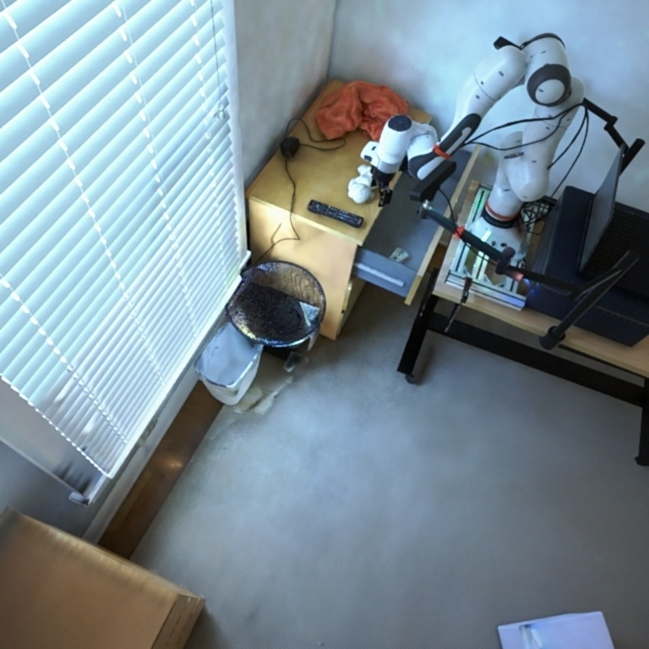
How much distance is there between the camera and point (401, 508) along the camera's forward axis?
217.4 cm

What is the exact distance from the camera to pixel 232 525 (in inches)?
81.89

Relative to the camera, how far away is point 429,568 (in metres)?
2.069

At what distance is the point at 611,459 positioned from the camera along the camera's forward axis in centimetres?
237.0

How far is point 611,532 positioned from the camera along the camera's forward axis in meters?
2.205

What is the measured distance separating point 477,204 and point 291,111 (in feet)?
2.769

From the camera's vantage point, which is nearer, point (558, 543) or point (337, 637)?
point (337, 637)

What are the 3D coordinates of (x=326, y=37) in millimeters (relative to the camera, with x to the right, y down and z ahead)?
(9, -1205, 2202)

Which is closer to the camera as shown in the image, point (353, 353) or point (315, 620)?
point (315, 620)

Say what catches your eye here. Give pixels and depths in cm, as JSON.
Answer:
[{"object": "wire basket", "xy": [318, 284], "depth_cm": 212.4}, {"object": "orange cloth", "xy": [373, 100], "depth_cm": 212.5}, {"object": "white bin", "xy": [226, 372], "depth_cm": 239.4}, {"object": "black remote control", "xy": [312, 207], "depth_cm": 191.4}]

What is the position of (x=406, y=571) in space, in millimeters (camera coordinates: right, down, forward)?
(323, 968, 2055)

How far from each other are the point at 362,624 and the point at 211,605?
1.852 ft

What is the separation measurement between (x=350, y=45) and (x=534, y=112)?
1090 mm

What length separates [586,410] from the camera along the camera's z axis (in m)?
2.481

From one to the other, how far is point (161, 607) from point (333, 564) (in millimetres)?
925

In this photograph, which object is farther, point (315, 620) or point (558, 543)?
point (558, 543)

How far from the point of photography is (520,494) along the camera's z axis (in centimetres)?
225.0

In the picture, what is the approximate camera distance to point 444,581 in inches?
80.66
